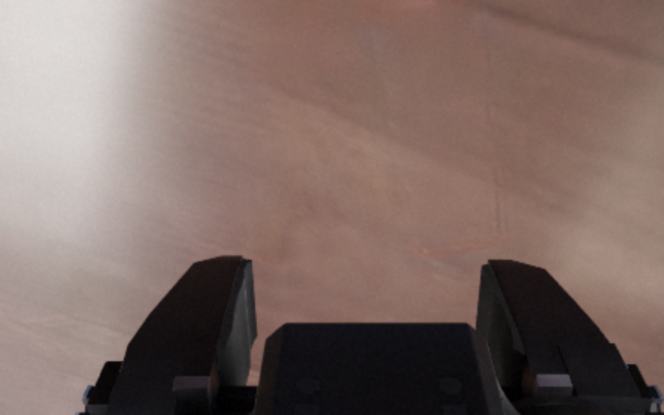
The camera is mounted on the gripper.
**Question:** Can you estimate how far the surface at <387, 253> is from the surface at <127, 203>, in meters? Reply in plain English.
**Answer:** The distance separating the surface at <127, 203> and the surface at <387, 253> is roughly 0.105 m.

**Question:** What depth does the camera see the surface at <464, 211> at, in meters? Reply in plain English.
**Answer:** Along the camera's viewing axis, the surface at <464, 211> is 0.296 m out.

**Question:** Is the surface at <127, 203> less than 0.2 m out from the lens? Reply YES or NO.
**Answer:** NO

